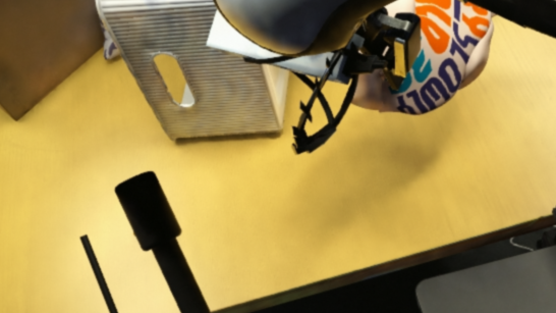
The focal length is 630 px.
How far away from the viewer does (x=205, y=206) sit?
853mm

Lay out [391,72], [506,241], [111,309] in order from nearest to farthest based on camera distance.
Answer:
[111,309]
[391,72]
[506,241]

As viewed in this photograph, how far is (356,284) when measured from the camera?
4.985 feet

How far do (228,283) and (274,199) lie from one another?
12.8 cm

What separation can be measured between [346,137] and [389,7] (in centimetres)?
25.8

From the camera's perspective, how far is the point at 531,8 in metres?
0.130

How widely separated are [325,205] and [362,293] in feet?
2.464

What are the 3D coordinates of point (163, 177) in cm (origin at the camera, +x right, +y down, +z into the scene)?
(-16.2, 3.0, 89.3)

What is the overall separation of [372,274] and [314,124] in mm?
230

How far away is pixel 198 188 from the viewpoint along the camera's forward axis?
0.871 m

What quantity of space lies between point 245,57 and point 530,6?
0.394 metres

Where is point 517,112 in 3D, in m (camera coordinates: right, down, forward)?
(0.320, -0.058, 0.833)

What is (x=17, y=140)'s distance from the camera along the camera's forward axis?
988mm

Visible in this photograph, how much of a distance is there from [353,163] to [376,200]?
0.064 meters

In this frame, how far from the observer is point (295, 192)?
836mm

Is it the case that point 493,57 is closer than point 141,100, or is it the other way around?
point 493,57

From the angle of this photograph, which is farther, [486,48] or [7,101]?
[7,101]

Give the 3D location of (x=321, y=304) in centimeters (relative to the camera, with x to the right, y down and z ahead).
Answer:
(10.4, 35.5, 151.2)

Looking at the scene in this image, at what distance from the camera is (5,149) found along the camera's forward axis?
3.223 feet

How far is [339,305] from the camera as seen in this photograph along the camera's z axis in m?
1.501

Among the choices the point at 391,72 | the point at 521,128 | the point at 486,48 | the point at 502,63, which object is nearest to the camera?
the point at 391,72

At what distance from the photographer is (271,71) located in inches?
33.25

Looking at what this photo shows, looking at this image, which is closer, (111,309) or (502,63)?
(111,309)
